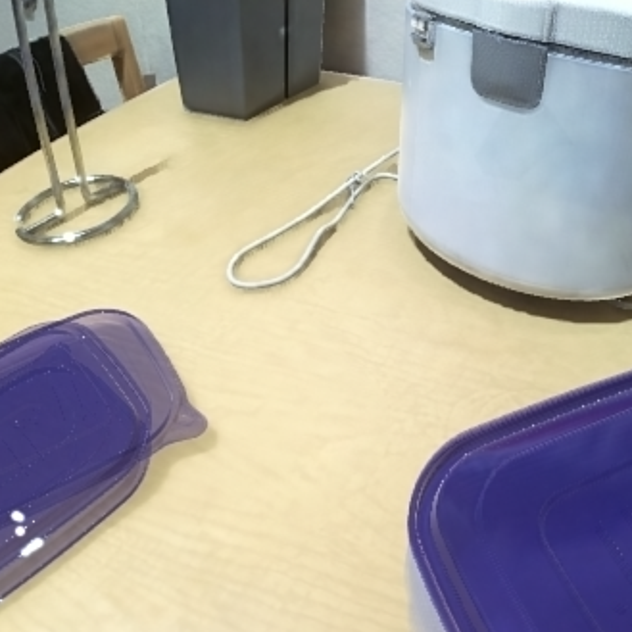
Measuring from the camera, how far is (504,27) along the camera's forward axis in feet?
1.045

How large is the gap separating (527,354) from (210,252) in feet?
0.913

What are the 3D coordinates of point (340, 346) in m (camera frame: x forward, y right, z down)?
(0.425, 0.017, 0.022)

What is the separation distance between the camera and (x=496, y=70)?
0.340 m

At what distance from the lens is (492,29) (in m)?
0.325

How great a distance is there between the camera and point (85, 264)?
0.519 meters

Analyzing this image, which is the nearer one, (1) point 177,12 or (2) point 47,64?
(1) point 177,12

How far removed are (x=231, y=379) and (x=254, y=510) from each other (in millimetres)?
105

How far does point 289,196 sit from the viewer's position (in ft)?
1.947

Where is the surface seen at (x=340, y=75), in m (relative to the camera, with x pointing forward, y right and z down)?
(0.896, 0.034, -0.374)

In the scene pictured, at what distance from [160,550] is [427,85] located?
0.343m

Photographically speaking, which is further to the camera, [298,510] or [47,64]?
[47,64]

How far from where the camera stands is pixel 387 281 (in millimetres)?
481

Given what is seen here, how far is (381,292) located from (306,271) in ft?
0.217

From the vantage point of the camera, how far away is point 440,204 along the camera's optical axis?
0.434 meters

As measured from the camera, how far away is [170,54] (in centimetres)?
106.9
